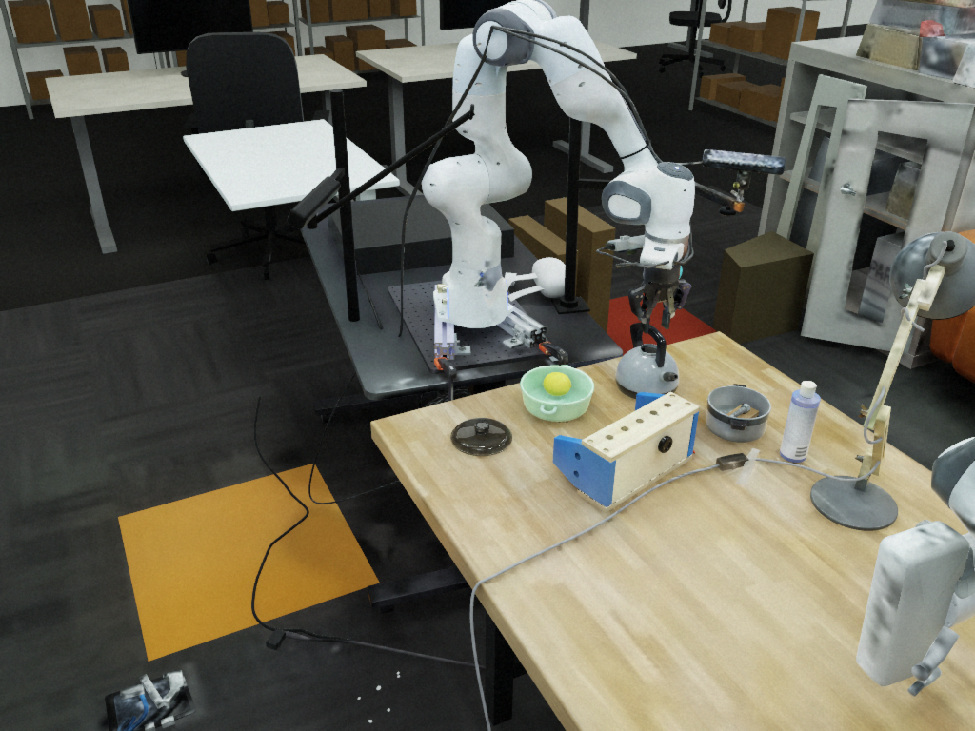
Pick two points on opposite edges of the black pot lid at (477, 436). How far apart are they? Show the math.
True size: about 12.3 cm
Opposite edges: (450, 436), (512, 436)
Size in pixels = 512 - 450 = 62 px
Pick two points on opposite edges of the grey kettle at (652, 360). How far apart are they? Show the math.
True size: about 11.8 cm
Opposite edges: (620, 360), (675, 360)
Size in pixels = 675 - 620 = 55 px
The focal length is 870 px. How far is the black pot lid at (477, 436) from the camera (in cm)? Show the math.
Distance from the camera = focal length * true size / size in pixels = 870 * 12.3 / 62 = 172.6 cm
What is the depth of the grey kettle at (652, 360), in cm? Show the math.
Distance from the camera = focal length * true size / size in pixels = 870 * 11.8 / 55 = 186.7 cm
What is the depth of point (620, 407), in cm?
185.6
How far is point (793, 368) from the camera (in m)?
3.49
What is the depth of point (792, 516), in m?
1.56
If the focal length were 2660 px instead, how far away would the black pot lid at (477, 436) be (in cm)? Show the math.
Distance from the camera = focal length * true size / size in pixels = 2660 * 12.3 / 62 = 527.7 cm
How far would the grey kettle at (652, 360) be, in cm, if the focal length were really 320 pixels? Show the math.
Distance from the camera = focal length * true size / size in pixels = 320 * 11.8 / 55 = 68.7 cm
